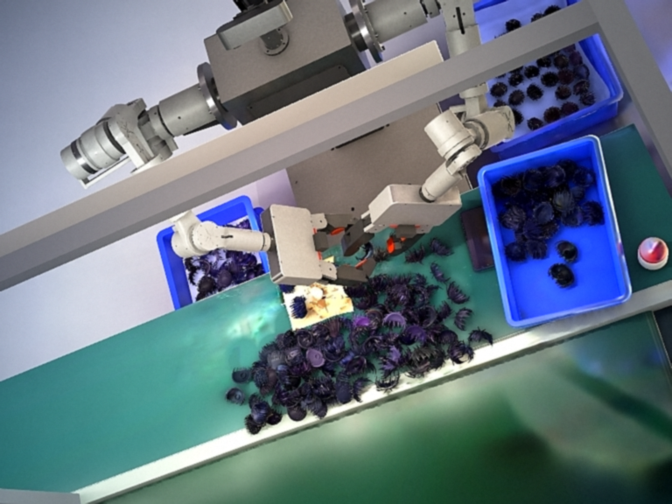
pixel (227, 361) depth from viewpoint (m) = 2.30
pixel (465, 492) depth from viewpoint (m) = 2.05
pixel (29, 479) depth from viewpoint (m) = 2.38
